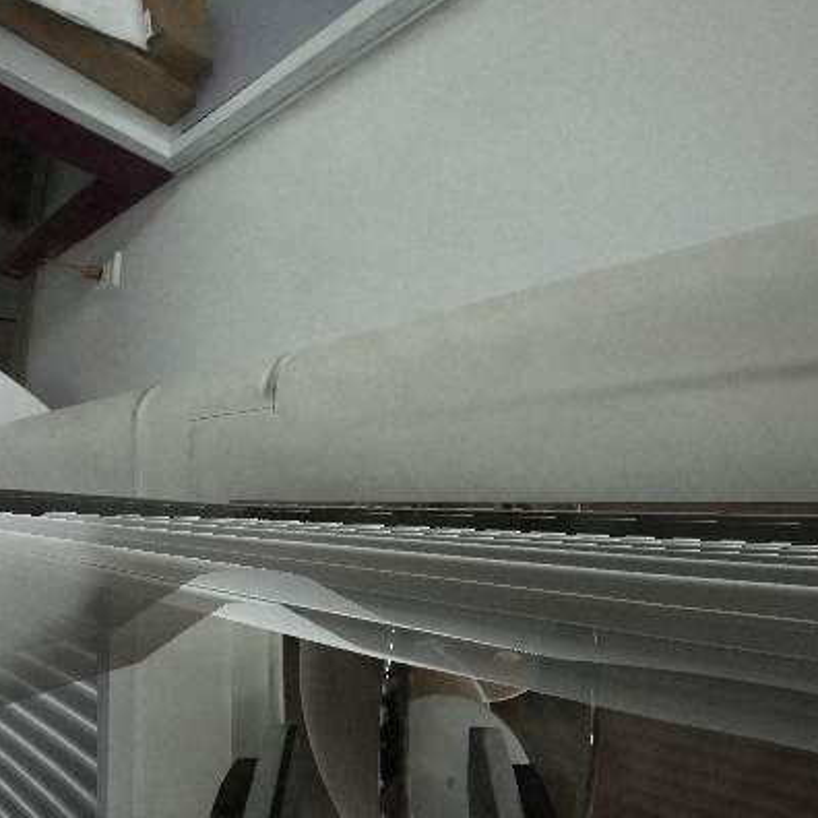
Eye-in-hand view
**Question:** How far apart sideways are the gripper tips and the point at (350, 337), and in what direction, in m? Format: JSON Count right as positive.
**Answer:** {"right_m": -0.007}

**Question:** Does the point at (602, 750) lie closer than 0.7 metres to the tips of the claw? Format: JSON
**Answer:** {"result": true}

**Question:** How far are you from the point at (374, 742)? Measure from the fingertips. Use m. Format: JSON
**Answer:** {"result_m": 0.016}

